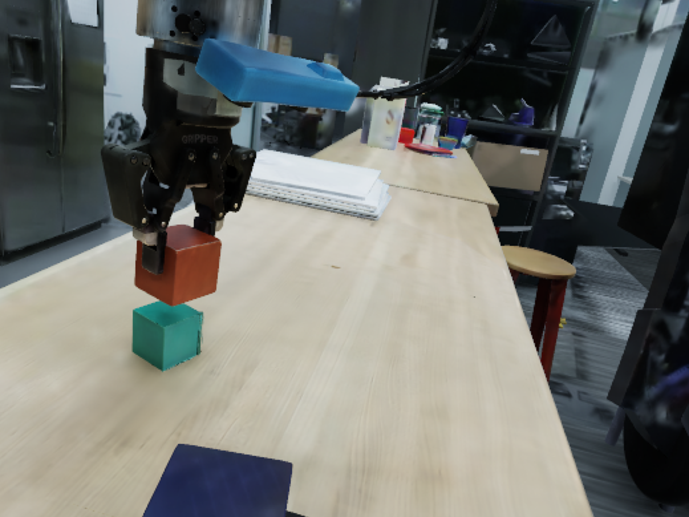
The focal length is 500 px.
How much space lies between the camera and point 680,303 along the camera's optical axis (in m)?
1.60

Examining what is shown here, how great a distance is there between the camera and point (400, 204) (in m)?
1.23

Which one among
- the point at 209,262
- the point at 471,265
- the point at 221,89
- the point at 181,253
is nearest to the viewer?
the point at 221,89

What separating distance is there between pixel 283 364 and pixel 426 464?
165 mm

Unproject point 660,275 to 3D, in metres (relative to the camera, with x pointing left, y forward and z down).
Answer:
(-1.055, 1.729, 0.057)

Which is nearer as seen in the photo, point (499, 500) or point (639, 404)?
point (499, 500)

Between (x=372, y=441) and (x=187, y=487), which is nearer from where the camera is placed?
(x=187, y=487)

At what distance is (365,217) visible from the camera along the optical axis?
1.04 metres

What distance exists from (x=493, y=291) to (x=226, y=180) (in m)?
0.48

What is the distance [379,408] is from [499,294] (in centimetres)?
38.5

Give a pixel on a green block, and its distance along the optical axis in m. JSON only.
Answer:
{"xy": [159, 326], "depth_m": 0.431}

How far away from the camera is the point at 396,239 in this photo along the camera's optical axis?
0.94 m

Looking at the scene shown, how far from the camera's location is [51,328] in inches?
18.69

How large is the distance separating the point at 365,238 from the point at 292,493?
0.62m

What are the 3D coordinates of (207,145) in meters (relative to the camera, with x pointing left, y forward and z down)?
(0.110, 0.397, -0.091)

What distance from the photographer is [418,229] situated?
1042mm

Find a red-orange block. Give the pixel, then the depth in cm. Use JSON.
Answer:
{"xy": [201, 271], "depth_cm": 42.0}

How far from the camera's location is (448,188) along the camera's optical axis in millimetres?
1523

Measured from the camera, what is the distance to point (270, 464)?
20.5cm
